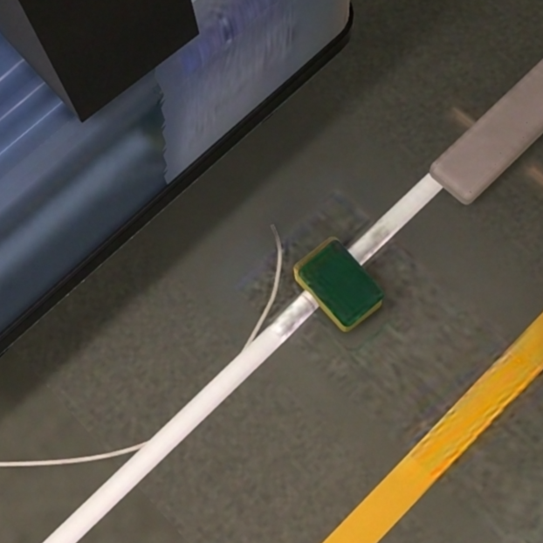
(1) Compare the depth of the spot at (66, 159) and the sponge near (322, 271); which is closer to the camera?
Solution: the spot at (66, 159)
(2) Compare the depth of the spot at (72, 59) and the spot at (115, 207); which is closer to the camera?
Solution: the spot at (72, 59)
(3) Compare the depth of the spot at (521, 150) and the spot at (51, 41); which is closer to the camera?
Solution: the spot at (51, 41)
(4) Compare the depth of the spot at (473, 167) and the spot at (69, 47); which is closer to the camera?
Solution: the spot at (69, 47)
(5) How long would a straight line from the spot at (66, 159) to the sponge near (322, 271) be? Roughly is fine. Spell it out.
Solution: thirty-nine centimetres
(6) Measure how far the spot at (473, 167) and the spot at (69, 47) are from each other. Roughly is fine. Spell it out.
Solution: sixty-one centimetres
